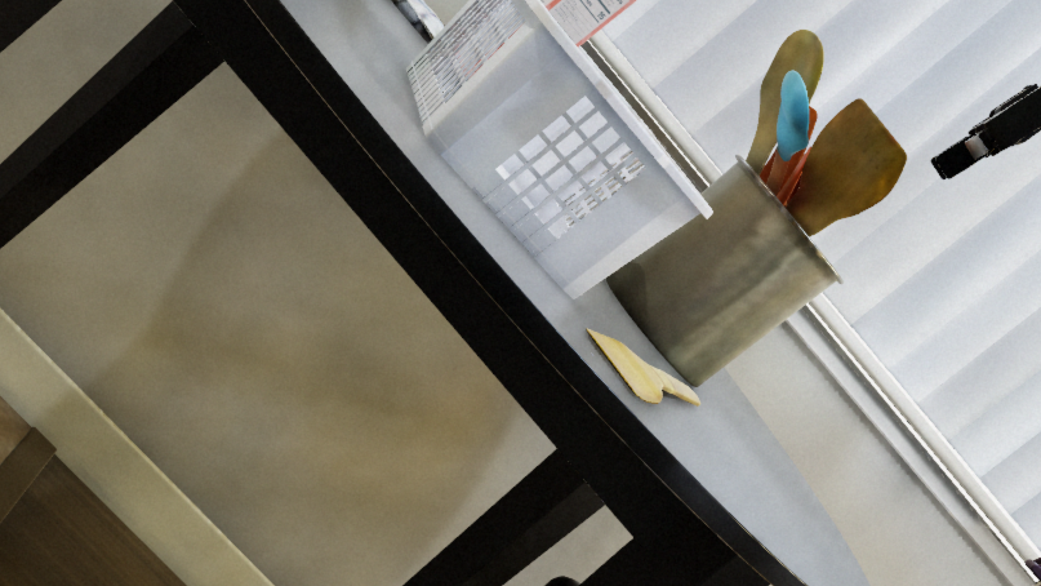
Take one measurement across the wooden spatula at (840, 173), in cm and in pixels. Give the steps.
Actual size: about 7.0 cm
Opposite edges: (814, 142), (869, 208)
Size in pixels = sqrt((869 - 814)^2 + (208 - 142)^2) = 86 px
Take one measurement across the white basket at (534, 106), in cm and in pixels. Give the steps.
Actual size: about 11.9 cm
Opposite edges: (473, 190), (608, 78)
Size in pixels = sqrt((608 - 473)^2 + (190 - 78)^2) = 175 px
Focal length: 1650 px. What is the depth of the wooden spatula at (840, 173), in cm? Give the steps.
Distance = focal length * actual size / size in pixels = 1650 * 7.0 / 86 = 134.3 cm
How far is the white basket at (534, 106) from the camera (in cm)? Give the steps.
Distance = focal length * actual size / size in pixels = 1650 * 11.9 / 175 = 112.2 cm
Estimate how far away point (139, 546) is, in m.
2.19
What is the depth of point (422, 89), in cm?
120.2
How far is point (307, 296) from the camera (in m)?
2.12
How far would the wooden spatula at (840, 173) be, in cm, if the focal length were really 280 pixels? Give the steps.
Distance = focal length * actual size / size in pixels = 280 * 7.0 / 86 = 22.8 cm
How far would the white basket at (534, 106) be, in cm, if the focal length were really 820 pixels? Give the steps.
Distance = focal length * actual size / size in pixels = 820 * 11.9 / 175 = 55.8 cm
